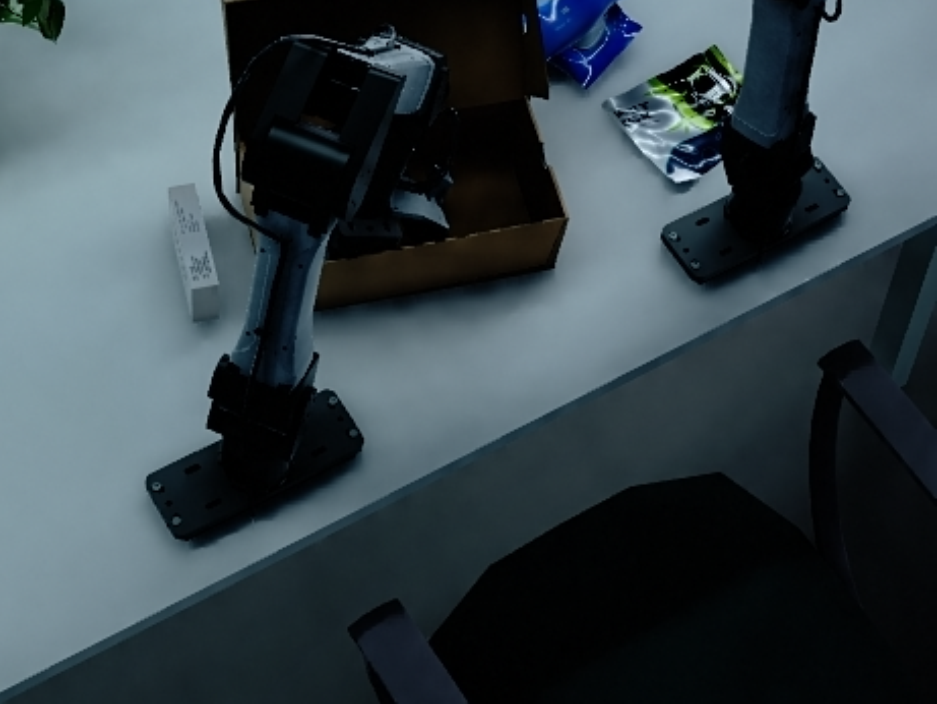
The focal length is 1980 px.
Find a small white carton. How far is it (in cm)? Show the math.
Location: (192, 235)
Opposite edges: (178, 185), (209, 319)
Size in the image = √((209 - 178)² + (319 - 185)²) = 138 px
Real size ≈ 13.3 cm
Distance from the camera = focal length × real size / size in the image = 1980 × 13.3 / 138 = 190.8 cm
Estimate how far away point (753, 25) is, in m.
1.801
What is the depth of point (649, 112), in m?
2.091
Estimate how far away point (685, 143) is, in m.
2.078
